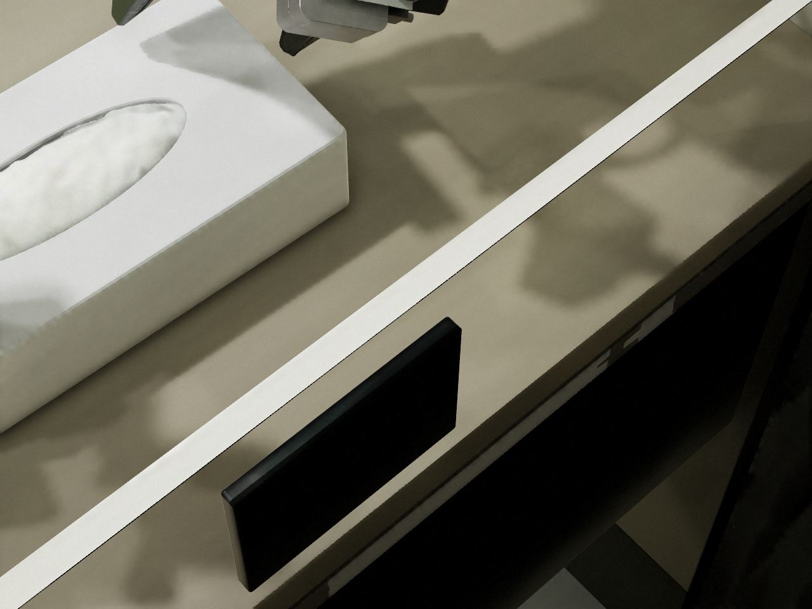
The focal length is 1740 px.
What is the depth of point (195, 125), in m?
0.842
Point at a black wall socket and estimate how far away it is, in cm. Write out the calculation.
Position in the image: (413, 366)
Endpoints: (231, 546), (459, 361)
Size in the image = sqrt((459 - 231)^2 + (546 - 361)^2) = 294 px
Physical size ≈ 12.5 cm
Distance from the camera = focal length * physical size / size in the image = 1740 * 12.5 / 294 = 74.0 cm
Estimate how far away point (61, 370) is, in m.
0.819
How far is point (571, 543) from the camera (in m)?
1.114
